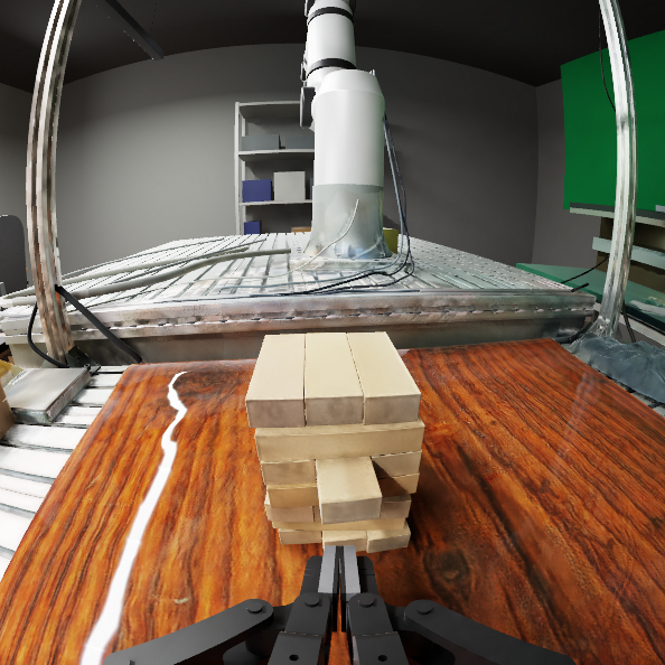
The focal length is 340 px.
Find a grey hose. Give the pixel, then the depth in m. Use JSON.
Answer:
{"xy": [92, 290], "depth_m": 0.366}

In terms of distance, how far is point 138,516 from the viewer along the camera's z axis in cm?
17.9

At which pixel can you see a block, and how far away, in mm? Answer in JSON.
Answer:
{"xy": [347, 447], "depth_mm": 142}

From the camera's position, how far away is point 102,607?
0.110m

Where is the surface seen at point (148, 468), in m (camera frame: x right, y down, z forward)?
(-0.146, 0.107, 0.224)

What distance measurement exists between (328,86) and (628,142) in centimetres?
53.6

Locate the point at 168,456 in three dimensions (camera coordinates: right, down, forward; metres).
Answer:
(-0.134, 0.100, 0.240)

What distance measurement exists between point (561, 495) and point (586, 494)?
23 millimetres

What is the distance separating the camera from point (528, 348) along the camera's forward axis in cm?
42.3

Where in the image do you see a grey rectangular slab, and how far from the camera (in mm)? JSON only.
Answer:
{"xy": [33, 387], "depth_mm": 286}

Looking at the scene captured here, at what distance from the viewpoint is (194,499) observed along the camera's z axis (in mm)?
200

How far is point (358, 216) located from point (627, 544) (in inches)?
23.07

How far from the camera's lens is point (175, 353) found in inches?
16.21

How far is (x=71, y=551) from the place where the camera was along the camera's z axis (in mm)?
138

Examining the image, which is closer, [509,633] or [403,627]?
[403,627]

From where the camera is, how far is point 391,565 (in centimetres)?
15.6

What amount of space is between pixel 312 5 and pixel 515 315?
2.886 ft

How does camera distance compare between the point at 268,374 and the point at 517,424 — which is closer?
the point at 268,374

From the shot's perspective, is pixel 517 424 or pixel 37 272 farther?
pixel 37 272

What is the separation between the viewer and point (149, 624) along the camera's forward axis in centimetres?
11.0
